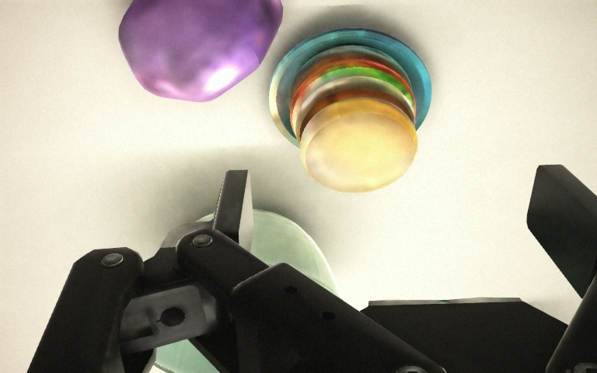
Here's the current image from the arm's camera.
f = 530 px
Q: Hey, which is nearer the camera, the surface at (384, 229) or the surface at (73, 287)?
Options: the surface at (73, 287) | the surface at (384, 229)
A: the surface at (73, 287)
Q: Between the surface at (265, 308) and the surface at (518, 134), what's closest to the camera?
Options: the surface at (518, 134) | the surface at (265, 308)
A: the surface at (265, 308)
Q: Would you say the surface at (410, 272) or the surface at (13, 113) is farther from the camera?
Options: the surface at (13, 113) | the surface at (410, 272)
A: the surface at (410, 272)
Q: How far off is the surface at (254, 109) from whoever took this picture?
Options: 34.9 centimeters | 18.3 centimeters
A: 34.9 centimeters
